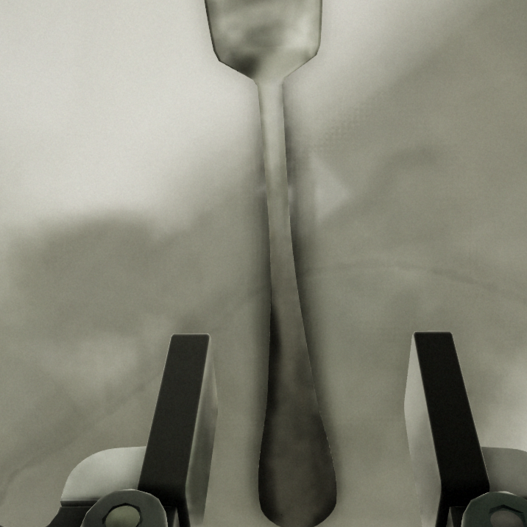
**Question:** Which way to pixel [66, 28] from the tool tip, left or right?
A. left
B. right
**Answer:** A.

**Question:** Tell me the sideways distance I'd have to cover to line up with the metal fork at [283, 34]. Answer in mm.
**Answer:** 6 mm left

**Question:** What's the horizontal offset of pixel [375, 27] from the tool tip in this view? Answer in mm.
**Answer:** 15 mm right

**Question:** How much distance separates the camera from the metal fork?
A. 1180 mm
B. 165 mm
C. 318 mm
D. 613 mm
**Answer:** B.

